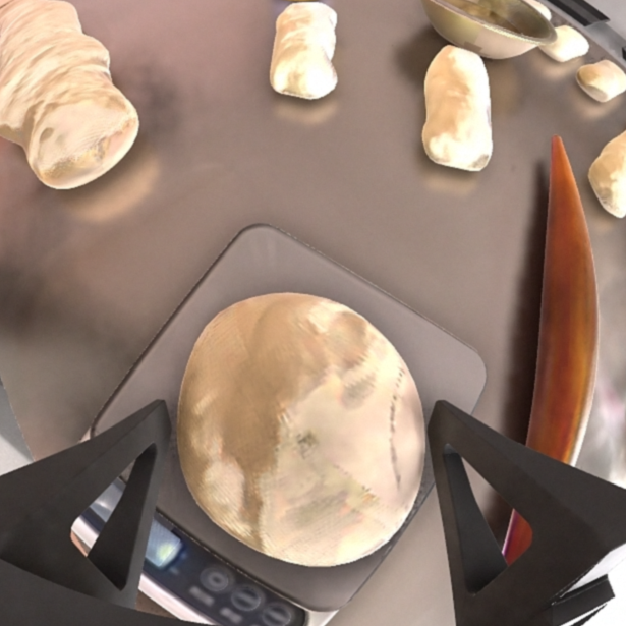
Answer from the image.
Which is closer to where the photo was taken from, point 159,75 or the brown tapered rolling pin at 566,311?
brown tapered rolling pin at 566,311
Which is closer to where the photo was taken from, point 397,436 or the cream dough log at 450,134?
point 397,436
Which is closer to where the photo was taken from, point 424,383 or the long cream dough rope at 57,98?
point 424,383
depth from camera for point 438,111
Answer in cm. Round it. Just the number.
20
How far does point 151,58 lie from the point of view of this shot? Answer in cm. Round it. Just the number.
24
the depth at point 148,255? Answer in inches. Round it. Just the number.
7
